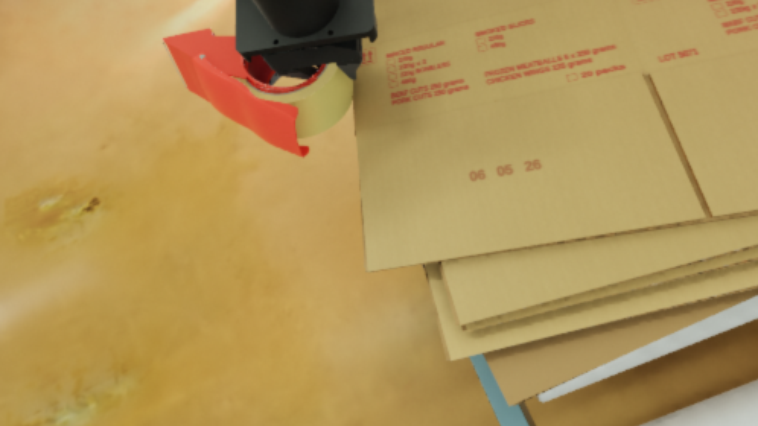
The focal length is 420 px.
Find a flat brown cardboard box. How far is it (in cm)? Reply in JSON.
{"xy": [530, 273], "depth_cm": 30.0}
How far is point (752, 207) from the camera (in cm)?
28.0
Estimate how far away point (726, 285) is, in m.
0.287
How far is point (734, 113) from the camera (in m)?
0.306
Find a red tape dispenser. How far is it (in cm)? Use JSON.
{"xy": [302, 114], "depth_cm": 35.6}
